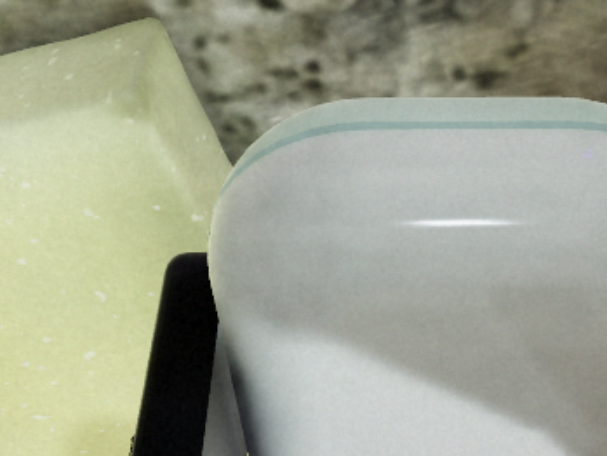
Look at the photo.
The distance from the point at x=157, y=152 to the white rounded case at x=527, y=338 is 7 cm.
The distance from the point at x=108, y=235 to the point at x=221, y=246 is 7 cm.
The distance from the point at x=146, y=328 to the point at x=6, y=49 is 5 cm.
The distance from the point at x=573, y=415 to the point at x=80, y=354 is 10 cm.
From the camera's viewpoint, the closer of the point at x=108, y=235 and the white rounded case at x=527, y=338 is the white rounded case at x=527, y=338.
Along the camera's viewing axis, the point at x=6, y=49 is 15 cm out.
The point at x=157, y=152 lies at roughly 13 cm from the camera.
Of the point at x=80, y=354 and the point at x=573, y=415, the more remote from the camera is the point at x=80, y=354.
